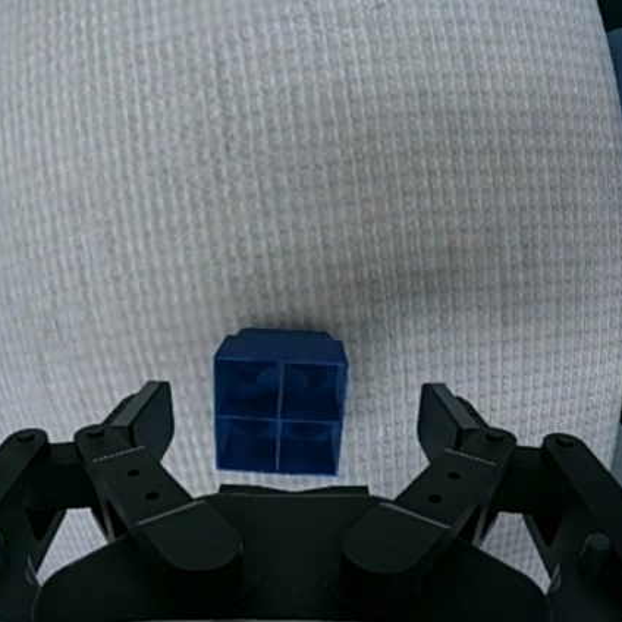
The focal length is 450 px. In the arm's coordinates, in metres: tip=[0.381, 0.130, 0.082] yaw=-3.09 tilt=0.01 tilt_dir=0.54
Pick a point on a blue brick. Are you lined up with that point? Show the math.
Blue brick: pixel (257, 421)
Spot straight below the gripper: (298, 324)
Gap right in the image ~ -0.024 m
Gap up in the image ~ -0.058 m
Image right, in the arm's axes = (cos(yaw), sin(yaw)) = (cos(-3.09), sin(-3.09)) = (-0.999, -0.052)
Image up, in the arm's axes = (-sin(yaw), cos(yaw)) = (0.052, -0.999)
Move = gap right * image right + gap up * image up = -0.024 * (-0.999, -0.052) + (-0.058) * (0.052, -0.999) = (0.021, 0.059) m
Target = tip + move = (0.381, 0.130) + (0.021, 0.059) = (0.402, 0.189) m
Length of the move = sqrt(0.021**2 + 0.059**2) = 0.063 m
Lined up (within 0.02 m)? 0.063 >= 0.02, so no
